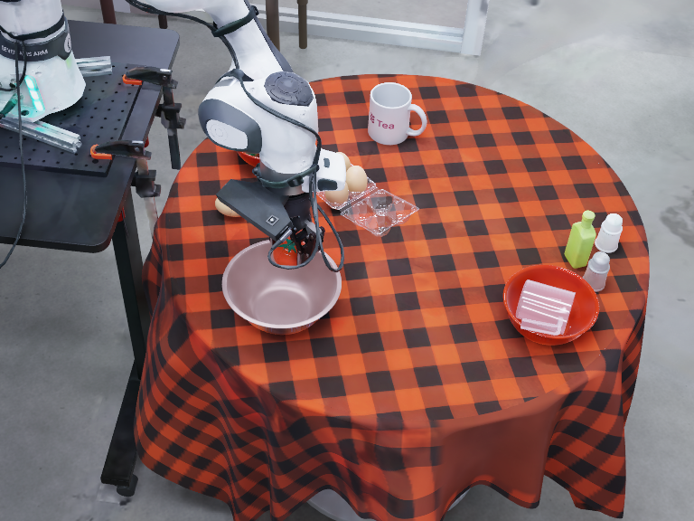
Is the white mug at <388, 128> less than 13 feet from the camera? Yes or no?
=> yes
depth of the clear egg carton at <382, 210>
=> approximately 6.3 feet
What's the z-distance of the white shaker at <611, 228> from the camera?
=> approximately 6.2 feet
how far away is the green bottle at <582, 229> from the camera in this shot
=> approximately 6.0 feet
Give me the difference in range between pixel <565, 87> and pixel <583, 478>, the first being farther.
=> approximately 5.0 feet
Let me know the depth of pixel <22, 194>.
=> approximately 5.9 feet
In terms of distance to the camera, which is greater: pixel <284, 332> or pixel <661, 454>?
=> pixel <661, 454>
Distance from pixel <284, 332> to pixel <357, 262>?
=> approximately 0.8 feet
